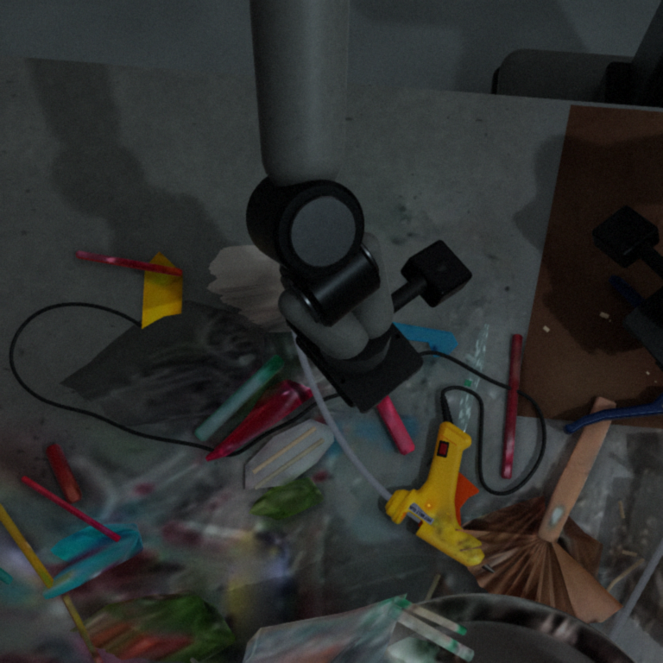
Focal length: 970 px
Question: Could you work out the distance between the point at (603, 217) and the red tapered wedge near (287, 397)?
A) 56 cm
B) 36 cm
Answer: B)

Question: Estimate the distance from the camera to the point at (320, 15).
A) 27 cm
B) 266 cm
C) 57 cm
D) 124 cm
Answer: C)

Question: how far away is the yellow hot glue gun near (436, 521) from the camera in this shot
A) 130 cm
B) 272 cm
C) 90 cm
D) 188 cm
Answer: C)

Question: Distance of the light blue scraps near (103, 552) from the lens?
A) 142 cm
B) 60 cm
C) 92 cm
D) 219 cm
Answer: C)

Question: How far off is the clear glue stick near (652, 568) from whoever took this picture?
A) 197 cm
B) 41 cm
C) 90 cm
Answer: C)

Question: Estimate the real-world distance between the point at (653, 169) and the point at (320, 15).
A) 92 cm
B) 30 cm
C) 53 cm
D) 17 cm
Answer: C)

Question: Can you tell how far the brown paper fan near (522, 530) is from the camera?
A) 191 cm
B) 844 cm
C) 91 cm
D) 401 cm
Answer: C)

